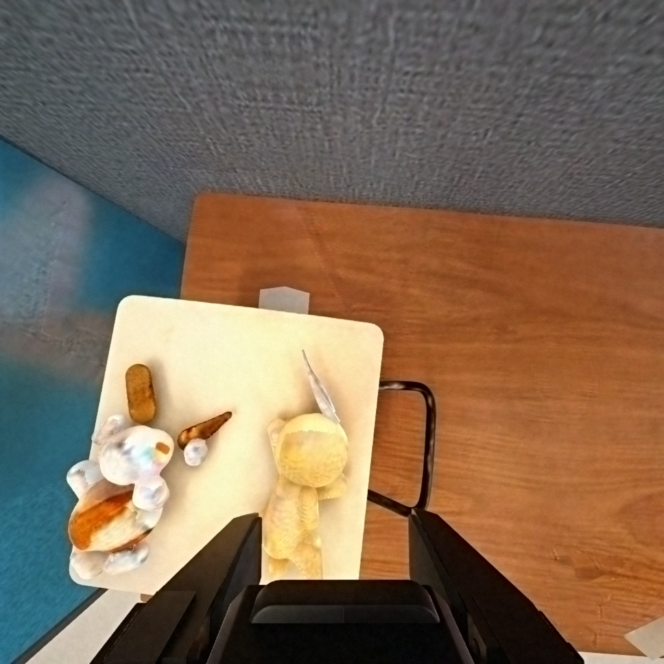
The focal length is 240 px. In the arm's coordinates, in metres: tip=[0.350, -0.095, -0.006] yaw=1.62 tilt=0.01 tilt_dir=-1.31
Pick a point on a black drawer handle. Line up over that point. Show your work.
Black drawer handle: pixel (425, 391)
Going straight down, the gripper lands at: (335, 495)
Error right in the image ≈ 0.069 m
Error up in the image ≈ 0.038 m
Image right, in the arm's axes = (cos(yaw), sin(yaw)) = (cos(1.62), sin(1.62)) = (-0.049, 0.999)
Image up, in the arm's axes = (-sin(yaw), cos(yaw)) = (-0.999, -0.049)
Move = error right × image right + error up × image up = 0.069 × (-0.049, 0.999) + 0.038 × (-0.999, -0.049) = (-0.041, 0.067) m
New position = tip + move = (0.350, -0.095) + (-0.041, 0.067) = (0.309, -0.028) m
Length of the move = √((-0.041)² + 0.067²) = 0.079 m
Lined up before moving (within 0.02 m)? 0.079 ≥ 0.02, so no
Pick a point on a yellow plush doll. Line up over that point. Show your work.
Yellow plush doll: pixel (314, 453)
Going straight down, the gripper lands at: (335, 495)
Error right in the image ≈ -0.009 m
Error up in the image ≈ 0.027 m
Image right, in the arm's axes = (cos(yaw), sin(yaw)) = (cos(1.62), sin(1.62)) = (-0.049, 0.999)
Image up, in the arm's axes = (-sin(yaw), cos(yaw)) = (-0.999, -0.049)
Move = error right × image right + error up × image up = -0.009 × (-0.049, 0.999) + 0.027 × (-0.999, -0.049) = (-0.027, -0.010) m
New position = tip + move = (0.350, -0.095) + (-0.027, -0.010) = (0.323, -0.105) m
Length of the move = √((-0.027)² + (-0.010)²) = 0.029 m
Lined up before moving (within 0.02 m)? 0.029 ≥ 0.02, so no
